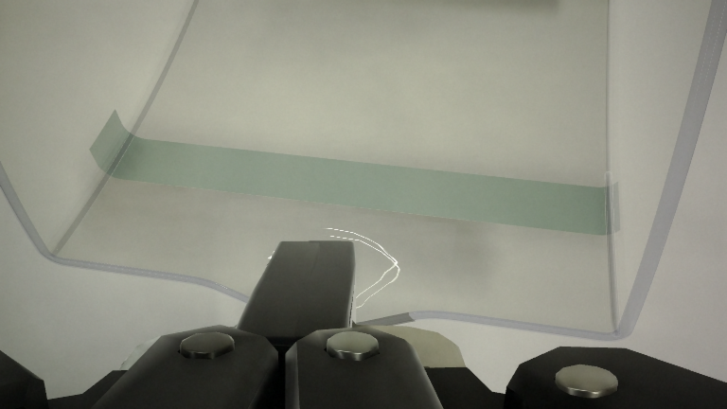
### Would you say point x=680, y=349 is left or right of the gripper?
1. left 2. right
2. right

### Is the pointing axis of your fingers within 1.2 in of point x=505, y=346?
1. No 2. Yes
1. No

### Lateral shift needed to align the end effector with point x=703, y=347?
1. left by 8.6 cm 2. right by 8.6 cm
2. right by 8.6 cm

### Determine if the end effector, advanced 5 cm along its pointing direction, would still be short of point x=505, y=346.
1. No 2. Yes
2. Yes

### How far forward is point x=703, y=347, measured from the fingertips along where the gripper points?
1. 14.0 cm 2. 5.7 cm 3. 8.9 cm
2. 5.7 cm

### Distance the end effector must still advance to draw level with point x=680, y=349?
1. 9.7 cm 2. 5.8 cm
2. 5.8 cm

